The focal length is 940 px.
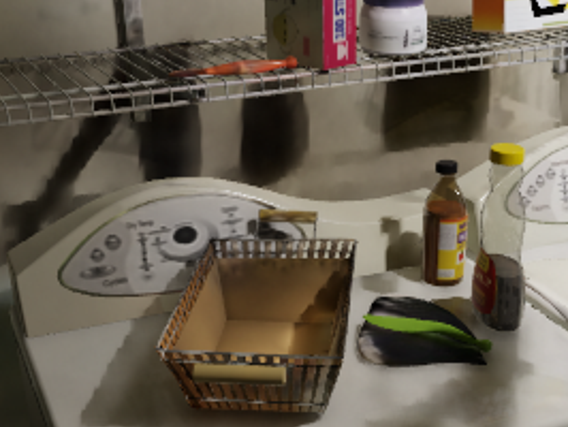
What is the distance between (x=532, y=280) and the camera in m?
1.380

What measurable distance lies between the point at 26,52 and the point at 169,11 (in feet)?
0.752

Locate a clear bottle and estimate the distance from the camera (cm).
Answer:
(500, 238), 120.2 cm

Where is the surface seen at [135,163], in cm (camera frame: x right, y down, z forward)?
(-24.3, -8.0, 159.9)

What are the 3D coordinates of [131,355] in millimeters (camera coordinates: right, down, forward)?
(-194, 182, 1208)

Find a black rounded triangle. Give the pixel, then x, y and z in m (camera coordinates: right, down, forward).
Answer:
[391,349], at (0.138, 0.173, 1.188)

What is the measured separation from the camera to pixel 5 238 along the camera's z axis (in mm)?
1548

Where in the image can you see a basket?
(276,317)

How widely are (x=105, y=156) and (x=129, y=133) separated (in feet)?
0.177

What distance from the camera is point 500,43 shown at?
149.2cm

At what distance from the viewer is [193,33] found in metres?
1.573

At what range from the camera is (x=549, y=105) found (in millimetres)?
1921

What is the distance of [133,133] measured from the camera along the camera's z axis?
1.582m

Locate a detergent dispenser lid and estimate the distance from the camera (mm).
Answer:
(560,276), 1393 mm

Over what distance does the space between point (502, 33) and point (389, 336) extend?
1.788 feet

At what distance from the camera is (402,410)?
107.4 centimetres

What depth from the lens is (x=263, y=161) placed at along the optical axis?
5.558ft
